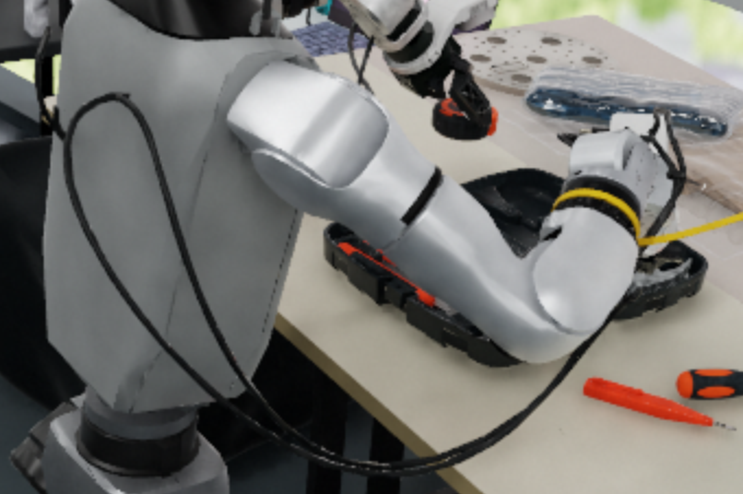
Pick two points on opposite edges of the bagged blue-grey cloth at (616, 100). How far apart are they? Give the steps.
True size ≈ 22.9 cm
Endpoints: (529, 88), (740, 119)
Size in the image = √((740 − 529)² + (119 − 88)²) = 213 px
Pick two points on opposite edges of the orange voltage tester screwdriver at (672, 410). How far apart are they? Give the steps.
True size ≈ 12.5 cm
Endpoints: (584, 384), (736, 429)
Size in the image = √((736 − 584)² + (429 − 384)²) = 159 px
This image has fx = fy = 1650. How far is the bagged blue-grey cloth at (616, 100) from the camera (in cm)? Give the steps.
Distance from the camera = focal length × true size / size in the image = 1650 × 22.9 / 213 = 177.4 cm
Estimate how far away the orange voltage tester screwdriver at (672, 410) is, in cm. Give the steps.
Distance from the camera = focal length × true size / size in the image = 1650 × 12.5 / 159 = 129.7 cm
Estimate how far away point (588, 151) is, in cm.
117.1
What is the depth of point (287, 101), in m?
1.039
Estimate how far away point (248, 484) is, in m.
2.483
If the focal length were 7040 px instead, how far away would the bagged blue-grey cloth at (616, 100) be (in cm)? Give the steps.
Distance from the camera = focal length × true size / size in the image = 7040 × 22.9 / 213 = 756.9 cm
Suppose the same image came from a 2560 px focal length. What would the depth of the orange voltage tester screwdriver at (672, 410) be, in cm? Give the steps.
Distance from the camera = focal length × true size / size in the image = 2560 × 12.5 / 159 = 201.3 cm
